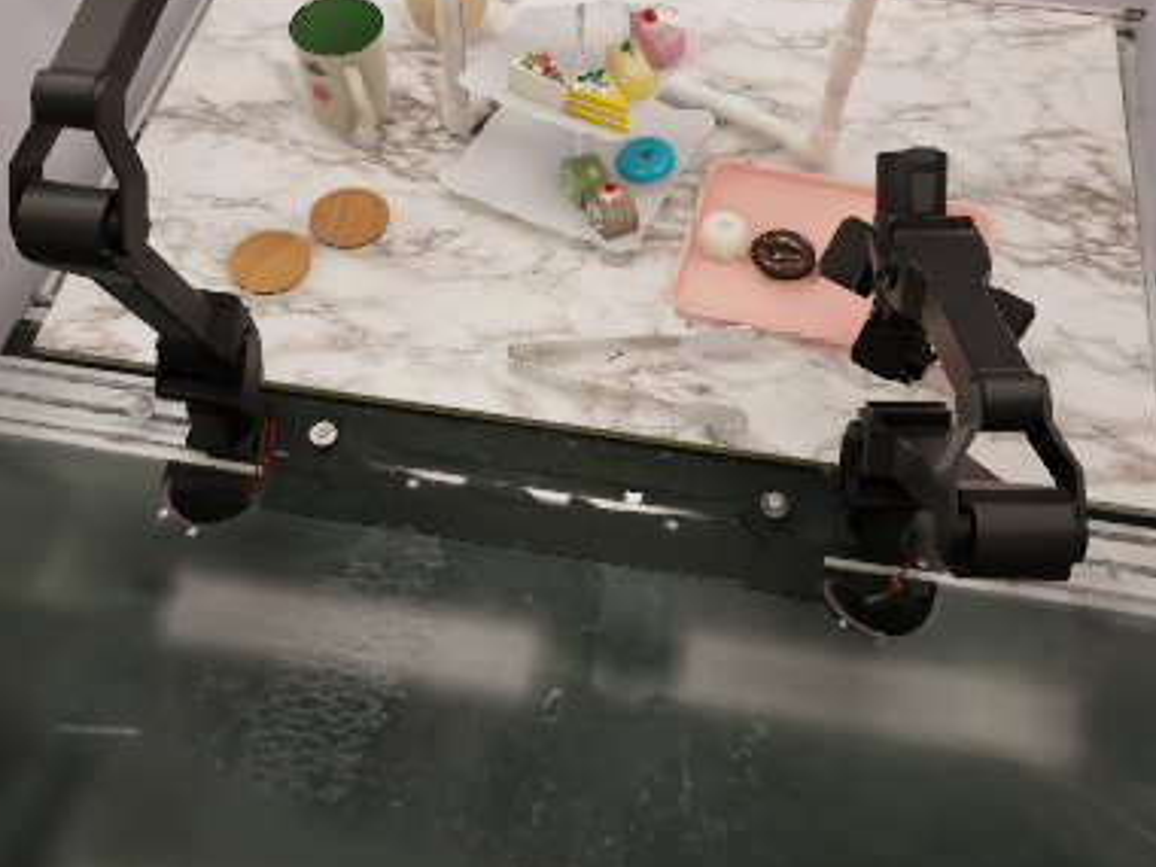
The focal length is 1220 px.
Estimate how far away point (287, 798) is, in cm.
97.3
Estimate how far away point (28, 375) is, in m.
1.21
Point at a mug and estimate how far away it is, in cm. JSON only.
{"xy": [339, 25], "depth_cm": 138.0}
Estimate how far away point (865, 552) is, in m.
1.07
